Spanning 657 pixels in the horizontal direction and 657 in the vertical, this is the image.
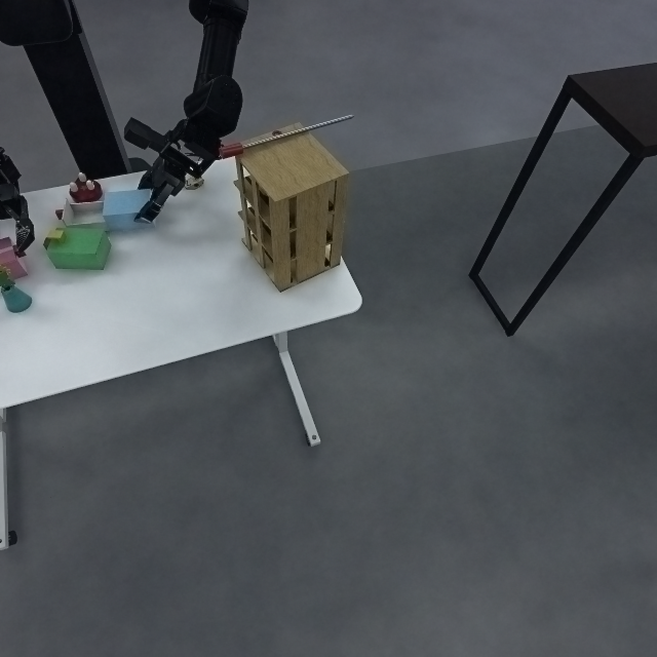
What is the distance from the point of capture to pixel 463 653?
1382mm

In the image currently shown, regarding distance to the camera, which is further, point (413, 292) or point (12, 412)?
point (413, 292)

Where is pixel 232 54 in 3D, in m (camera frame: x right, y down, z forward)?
(-0.211, -0.601, 1.065)

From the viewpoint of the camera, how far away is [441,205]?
7.912 ft

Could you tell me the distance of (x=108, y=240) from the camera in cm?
110.4

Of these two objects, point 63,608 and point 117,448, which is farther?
point 117,448

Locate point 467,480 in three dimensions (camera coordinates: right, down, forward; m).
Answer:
(0.475, 0.521, 1.657)

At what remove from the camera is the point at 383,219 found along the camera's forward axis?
2.338m

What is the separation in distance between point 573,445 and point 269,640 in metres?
1.208

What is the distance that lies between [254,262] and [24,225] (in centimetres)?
47.9

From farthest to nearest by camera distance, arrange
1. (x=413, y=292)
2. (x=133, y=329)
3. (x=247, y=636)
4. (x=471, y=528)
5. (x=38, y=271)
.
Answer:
(x=413, y=292) → (x=471, y=528) → (x=247, y=636) → (x=38, y=271) → (x=133, y=329)

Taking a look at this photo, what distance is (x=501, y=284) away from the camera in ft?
7.046

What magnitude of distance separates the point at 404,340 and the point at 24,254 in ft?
4.413

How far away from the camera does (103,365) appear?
0.950 meters

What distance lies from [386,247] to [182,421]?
1.173m

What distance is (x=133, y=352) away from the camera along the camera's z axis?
0.970 metres

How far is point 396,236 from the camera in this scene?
89.70 inches
